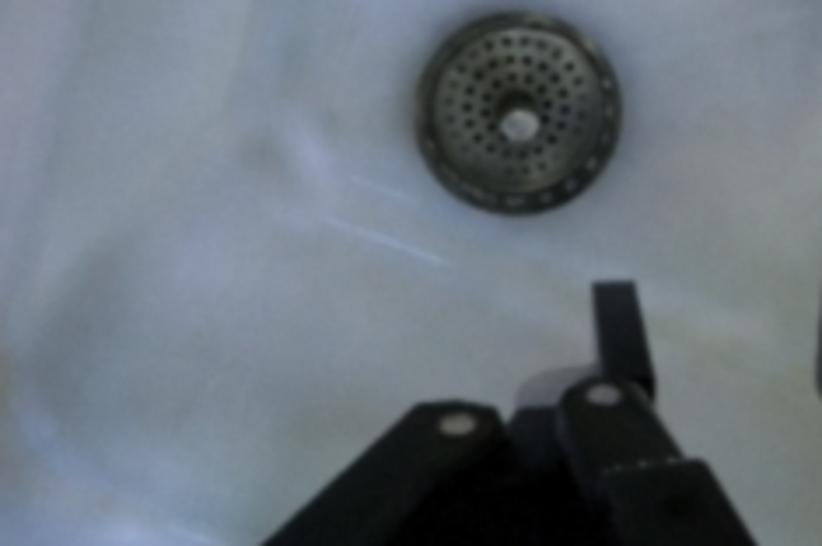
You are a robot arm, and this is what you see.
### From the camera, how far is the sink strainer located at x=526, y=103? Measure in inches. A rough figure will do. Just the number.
16

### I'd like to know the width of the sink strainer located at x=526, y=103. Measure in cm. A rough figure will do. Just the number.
8

